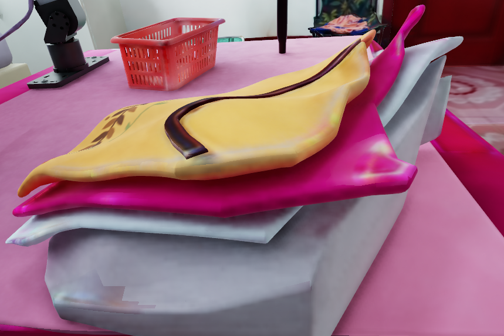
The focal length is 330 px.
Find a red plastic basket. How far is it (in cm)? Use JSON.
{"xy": [169, 77], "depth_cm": 57.2}
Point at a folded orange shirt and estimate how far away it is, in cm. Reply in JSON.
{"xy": [222, 142], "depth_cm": 15.0}
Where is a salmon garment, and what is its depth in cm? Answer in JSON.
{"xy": [332, 26], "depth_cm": 203.9}
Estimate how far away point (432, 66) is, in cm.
26.4
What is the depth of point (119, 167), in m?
0.162
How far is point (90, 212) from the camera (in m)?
0.204
